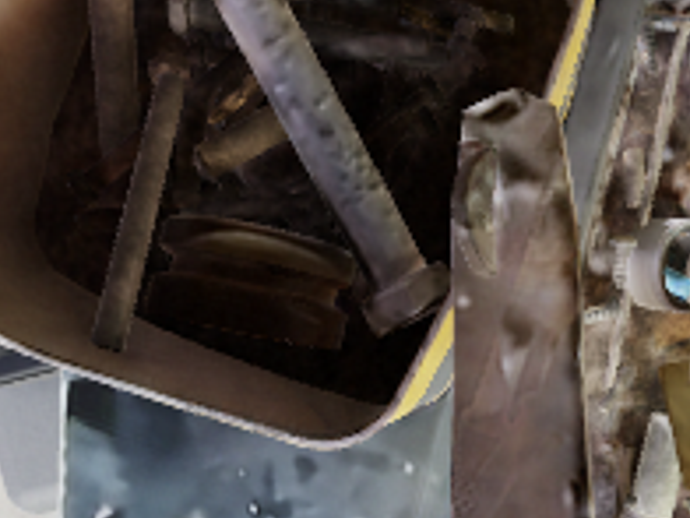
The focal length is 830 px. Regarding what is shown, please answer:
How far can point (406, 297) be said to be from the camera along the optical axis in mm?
205

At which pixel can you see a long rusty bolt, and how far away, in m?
(325, 160), 0.217 m

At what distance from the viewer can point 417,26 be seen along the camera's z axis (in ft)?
0.77

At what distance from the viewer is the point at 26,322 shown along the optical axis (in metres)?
0.20

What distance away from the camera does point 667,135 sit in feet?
0.81

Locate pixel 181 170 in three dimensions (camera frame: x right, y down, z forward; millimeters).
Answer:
(-40, -22, 242)

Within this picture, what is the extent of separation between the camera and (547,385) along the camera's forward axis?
0.11 meters

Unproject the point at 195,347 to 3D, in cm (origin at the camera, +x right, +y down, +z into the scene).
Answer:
(-3.8, 2.6, 24.0)

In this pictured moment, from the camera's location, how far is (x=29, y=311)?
0.21 meters

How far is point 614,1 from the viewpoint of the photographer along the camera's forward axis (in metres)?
0.22

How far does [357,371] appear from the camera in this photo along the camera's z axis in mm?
232

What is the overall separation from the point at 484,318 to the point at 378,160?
0.12m
